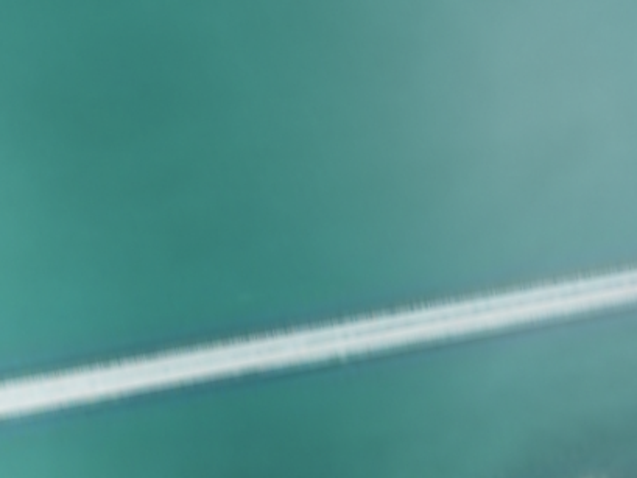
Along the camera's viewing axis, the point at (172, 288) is 18.4 cm out.
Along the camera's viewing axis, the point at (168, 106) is 18.0 cm out.
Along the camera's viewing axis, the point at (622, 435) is 17.3 cm out.
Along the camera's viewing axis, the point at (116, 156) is 18.3 cm out.
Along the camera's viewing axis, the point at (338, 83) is 17.4 cm out.
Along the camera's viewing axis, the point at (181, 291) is 18.3 cm out.
